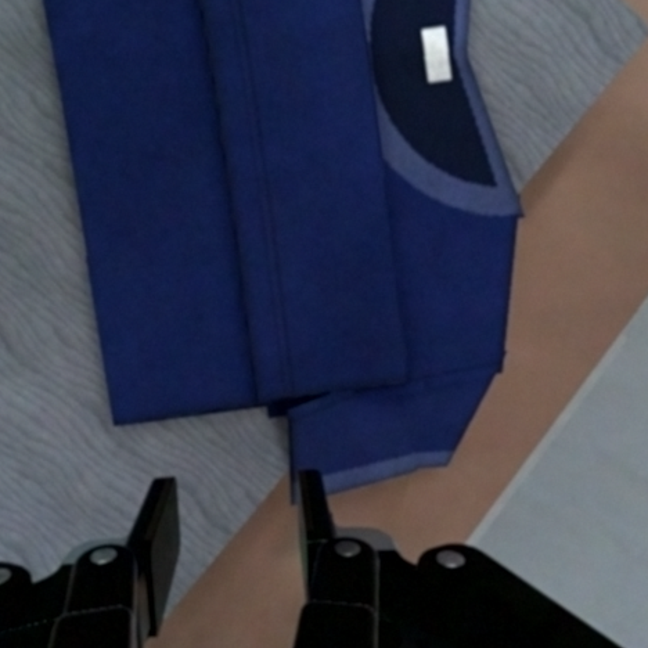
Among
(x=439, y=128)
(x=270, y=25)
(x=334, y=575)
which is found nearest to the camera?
(x=334, y=575)

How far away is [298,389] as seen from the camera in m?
0.30

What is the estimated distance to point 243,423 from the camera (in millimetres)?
305

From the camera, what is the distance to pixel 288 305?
29.5 centimetres

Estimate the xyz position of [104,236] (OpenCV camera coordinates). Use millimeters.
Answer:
(-108, -43, 285)

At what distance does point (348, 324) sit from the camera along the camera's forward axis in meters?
0.30

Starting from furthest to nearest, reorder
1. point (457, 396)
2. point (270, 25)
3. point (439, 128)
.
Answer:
point (457, 396) > point (439, 128) > point (270, 25)

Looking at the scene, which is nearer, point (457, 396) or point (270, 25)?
point (270, 25)

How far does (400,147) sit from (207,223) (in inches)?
4.17

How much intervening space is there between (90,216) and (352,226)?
128mm

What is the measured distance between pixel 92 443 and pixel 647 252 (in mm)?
373

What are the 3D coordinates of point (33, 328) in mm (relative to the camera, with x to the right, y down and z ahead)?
(-146, 2, 287)

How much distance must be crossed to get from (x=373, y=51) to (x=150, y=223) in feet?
0.46

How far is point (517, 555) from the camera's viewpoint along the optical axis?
1.24 meters

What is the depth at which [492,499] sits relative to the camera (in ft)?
1.34

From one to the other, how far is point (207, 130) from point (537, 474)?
1137mm

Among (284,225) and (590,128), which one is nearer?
(284,225)

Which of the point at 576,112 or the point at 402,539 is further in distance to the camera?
the point at 402,539

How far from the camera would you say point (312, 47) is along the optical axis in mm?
296

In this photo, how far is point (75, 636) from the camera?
83 millimetres

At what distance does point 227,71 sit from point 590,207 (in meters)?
0.26

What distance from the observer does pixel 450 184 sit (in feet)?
1.04

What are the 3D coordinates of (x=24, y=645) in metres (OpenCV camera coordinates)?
(-0.054, 0.058, 0.100)
